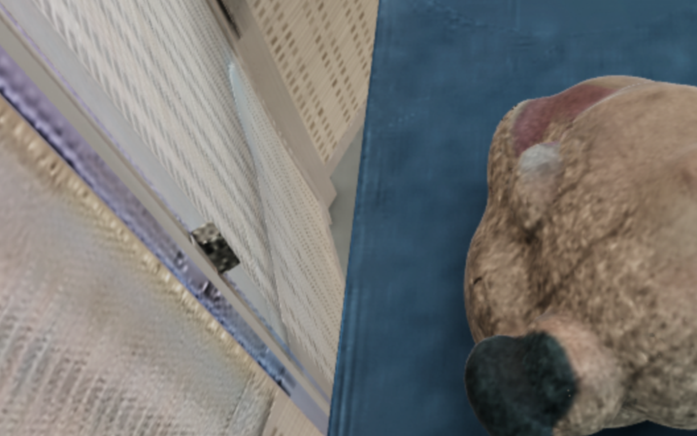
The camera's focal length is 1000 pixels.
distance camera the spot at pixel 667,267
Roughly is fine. 40cm
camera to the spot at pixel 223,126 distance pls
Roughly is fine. 79cm
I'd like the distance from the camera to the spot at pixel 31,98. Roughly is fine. 39cm
